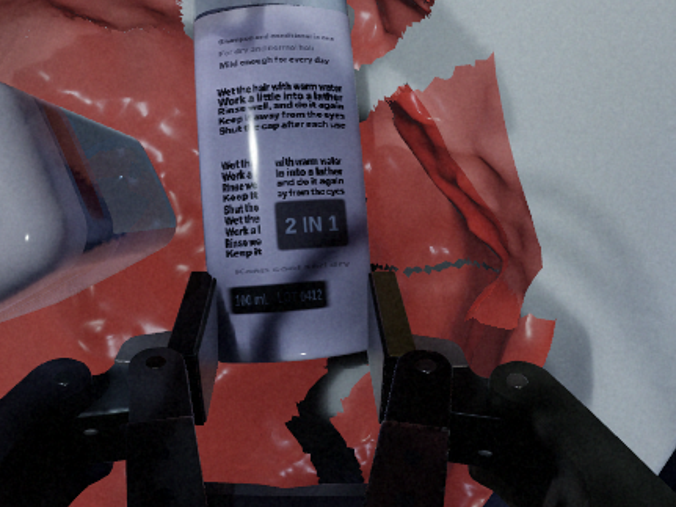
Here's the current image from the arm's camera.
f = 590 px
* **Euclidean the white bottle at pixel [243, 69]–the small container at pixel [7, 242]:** 8.4 cm
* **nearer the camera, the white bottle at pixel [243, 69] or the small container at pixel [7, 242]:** the small container
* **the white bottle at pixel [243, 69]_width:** 4.4 cm
